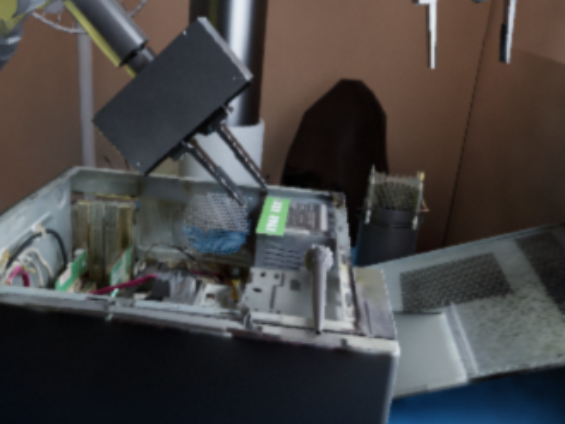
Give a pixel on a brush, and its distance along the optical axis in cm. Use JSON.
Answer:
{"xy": [318, 256], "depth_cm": 58.8}

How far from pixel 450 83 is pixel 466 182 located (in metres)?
0.306

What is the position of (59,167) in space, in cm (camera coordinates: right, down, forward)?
(-77.8, -15.1, 219.6)

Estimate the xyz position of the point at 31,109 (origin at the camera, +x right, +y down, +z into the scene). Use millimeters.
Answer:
(-851, -345, 2147)

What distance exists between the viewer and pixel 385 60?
194.8cm

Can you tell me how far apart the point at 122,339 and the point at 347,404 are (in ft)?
0.562

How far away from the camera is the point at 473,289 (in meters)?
0.816

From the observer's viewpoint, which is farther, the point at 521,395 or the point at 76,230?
the point at 76,230

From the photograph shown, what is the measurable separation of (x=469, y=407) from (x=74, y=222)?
1.808 ft

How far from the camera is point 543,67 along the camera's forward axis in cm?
124.0

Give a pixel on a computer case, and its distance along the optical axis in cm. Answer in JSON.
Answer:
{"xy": [139, 366], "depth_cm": 46.3}

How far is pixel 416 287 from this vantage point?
2.860 feet

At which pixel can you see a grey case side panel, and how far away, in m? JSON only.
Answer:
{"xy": [437, 313], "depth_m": 0.782}

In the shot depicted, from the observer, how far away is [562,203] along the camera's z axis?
1020mm

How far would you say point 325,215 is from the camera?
30.39 inches

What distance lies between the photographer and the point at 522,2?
1487mm

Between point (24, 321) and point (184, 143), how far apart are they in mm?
308

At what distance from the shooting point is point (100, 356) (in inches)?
18.19

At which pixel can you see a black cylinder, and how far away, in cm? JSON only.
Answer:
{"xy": [385, 232], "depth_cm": 100.0}
